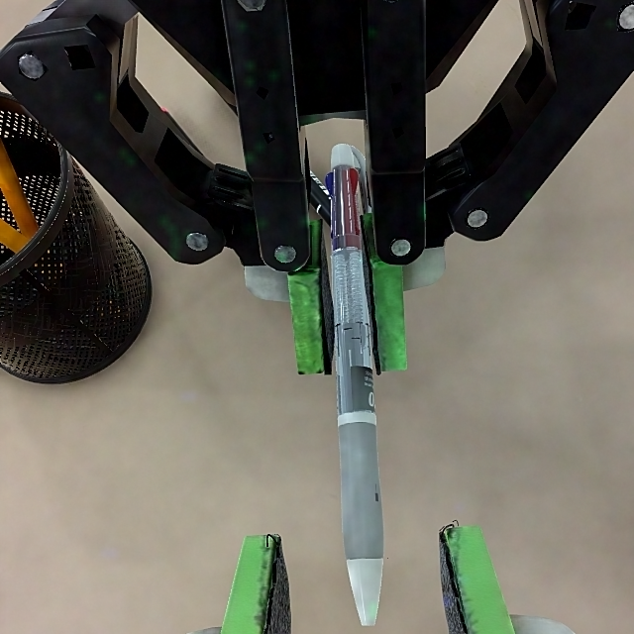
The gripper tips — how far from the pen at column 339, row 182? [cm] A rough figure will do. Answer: 12 centimetres.
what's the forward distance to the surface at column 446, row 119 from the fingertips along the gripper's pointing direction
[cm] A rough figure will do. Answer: 23 centimetres.
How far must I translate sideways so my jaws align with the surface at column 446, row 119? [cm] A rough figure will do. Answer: 5 centimetres right.
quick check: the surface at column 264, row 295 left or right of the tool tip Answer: Left.
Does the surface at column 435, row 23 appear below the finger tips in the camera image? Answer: No.
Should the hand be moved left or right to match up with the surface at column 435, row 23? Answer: Right.
